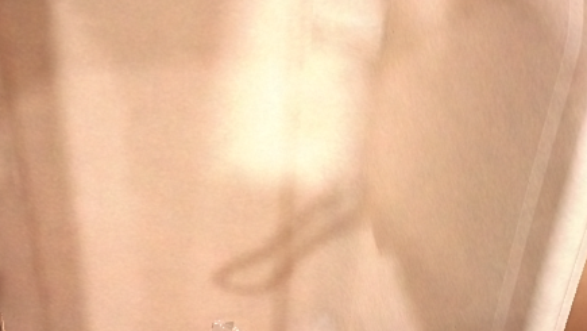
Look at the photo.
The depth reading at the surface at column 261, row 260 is 15.4 centimeters.
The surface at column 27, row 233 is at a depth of 15.4 centimeters.
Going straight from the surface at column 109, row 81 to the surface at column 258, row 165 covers 3.1 centimeters.
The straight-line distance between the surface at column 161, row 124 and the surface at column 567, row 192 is 7.6 centimeters.
